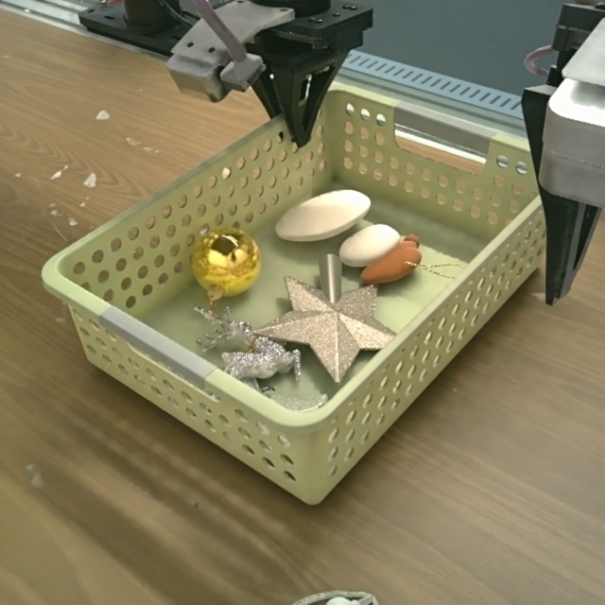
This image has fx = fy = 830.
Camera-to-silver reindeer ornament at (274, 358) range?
~521 mm.
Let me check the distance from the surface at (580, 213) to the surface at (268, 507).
~258 mm.
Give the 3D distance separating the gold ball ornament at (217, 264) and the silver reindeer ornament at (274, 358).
~82 mm.
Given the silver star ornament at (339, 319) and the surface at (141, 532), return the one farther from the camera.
The silver star ornament at (339, 319).
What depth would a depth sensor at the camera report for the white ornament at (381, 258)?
~591 mm.
